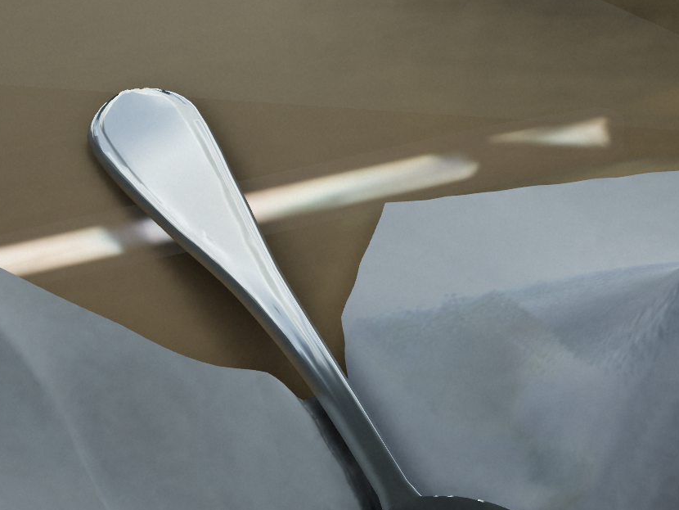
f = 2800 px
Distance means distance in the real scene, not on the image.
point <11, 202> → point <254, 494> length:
10.6cm
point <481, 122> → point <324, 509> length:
11.1cm
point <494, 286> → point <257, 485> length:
6.7cm
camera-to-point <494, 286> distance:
50.3cm
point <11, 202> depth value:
54.0cm
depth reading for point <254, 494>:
46.0cm
